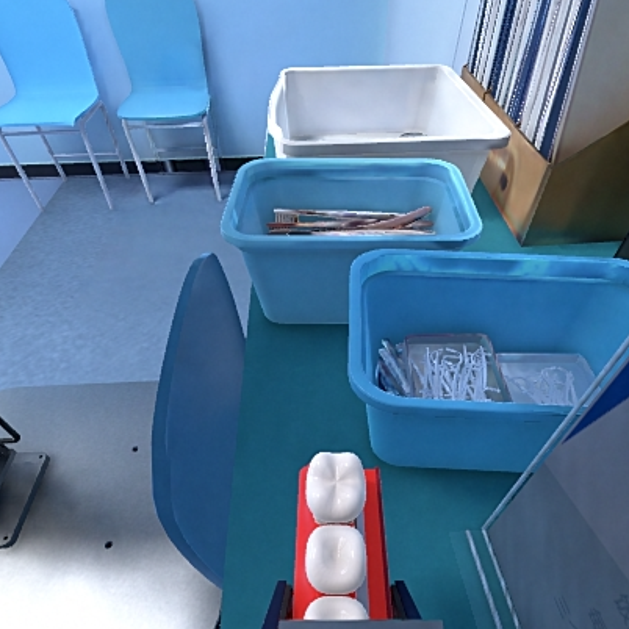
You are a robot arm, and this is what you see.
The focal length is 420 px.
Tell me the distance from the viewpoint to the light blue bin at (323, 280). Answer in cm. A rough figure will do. I'd say 41 centimetres.
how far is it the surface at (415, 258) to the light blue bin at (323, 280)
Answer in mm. That's roughly 93 millimetres.
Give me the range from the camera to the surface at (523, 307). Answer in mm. About 365 millimetres from the camera.
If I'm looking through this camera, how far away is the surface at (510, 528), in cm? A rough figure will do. Approximately 24 centimetres.
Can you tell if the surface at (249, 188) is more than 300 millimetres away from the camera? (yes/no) Yes.
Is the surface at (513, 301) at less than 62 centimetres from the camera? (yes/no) Yes.
